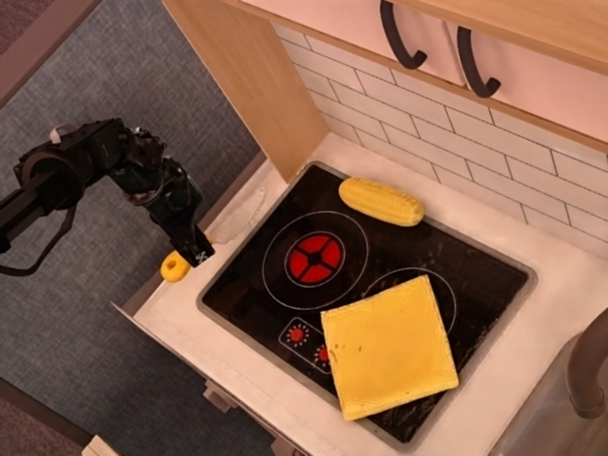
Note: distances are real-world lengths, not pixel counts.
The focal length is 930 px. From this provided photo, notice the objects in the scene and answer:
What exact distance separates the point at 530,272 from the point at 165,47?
42.0 centimetres

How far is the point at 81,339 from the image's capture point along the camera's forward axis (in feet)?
3.324

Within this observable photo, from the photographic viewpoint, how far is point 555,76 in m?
0.483

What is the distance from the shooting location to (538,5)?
15.27 inches

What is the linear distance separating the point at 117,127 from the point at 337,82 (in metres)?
0.215

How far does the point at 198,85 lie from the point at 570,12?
2.122 feet

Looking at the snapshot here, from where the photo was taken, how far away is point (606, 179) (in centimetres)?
67.2

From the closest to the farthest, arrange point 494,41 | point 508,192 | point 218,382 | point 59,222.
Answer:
point 494,41, point 508,192, point 218,382, point 59,222

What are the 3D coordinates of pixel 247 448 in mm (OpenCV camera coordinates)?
(-82, 319, 1347)

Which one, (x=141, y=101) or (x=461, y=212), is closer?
(x=461, y=212)

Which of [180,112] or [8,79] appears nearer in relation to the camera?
[8,79]

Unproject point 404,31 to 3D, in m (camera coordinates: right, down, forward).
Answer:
(0.059, -0.116, 0.550)

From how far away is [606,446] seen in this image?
2.536 feet

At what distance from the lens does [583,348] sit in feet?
1.920

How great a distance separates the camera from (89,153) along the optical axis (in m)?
0.727

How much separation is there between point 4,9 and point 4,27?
7.4 cm

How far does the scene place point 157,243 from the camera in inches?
40.89
